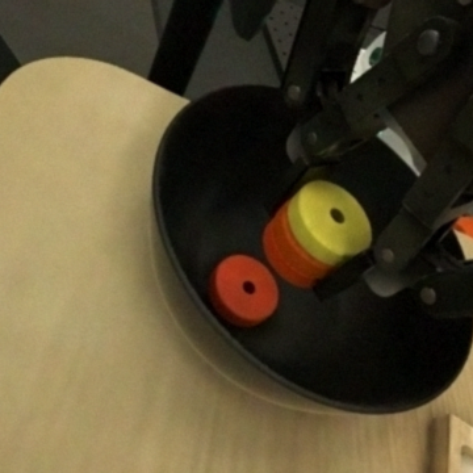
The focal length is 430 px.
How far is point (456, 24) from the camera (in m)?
0.113
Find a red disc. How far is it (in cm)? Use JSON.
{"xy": [233, 293], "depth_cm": 20.7}
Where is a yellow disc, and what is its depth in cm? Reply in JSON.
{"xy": [313, 218], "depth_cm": 16.4}
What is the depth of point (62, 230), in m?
0.198
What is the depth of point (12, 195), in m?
0.196
